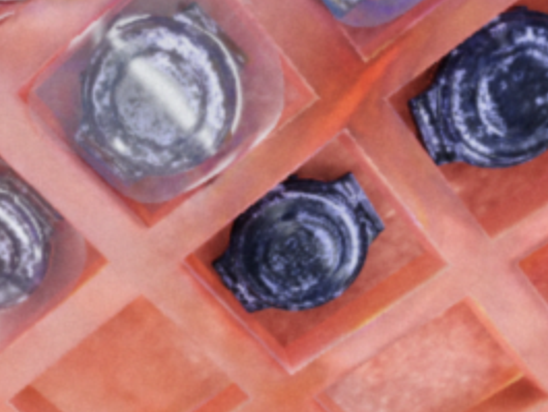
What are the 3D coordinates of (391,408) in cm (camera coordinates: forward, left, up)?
(20.0, -4.5, -8.1)

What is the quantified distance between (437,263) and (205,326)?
81mm

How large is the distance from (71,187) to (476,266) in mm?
134

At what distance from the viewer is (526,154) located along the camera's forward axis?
16.6 centimetres

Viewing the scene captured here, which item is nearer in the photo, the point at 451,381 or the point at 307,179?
the point at 307,179

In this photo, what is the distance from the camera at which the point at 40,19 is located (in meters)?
0.123

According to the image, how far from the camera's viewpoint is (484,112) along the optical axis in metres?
0.158

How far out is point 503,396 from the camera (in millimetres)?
204

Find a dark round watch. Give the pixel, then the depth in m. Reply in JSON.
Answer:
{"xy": [286, 247], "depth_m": 0.157}

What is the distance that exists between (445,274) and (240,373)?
0.251 ft

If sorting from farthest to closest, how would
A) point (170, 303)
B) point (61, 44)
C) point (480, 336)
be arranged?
1. point (480, 336)
2. point (170, 303)
3. point (61, 44)

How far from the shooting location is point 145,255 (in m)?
0.147

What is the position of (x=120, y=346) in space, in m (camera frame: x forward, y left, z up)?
(0.170, 0.058, -0.053)

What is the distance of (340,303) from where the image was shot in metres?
0.182

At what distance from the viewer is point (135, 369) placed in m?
0.174

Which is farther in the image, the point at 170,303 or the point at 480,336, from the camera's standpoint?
the point at 480,336

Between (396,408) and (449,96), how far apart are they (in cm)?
12.3

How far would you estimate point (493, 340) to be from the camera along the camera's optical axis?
199 mm
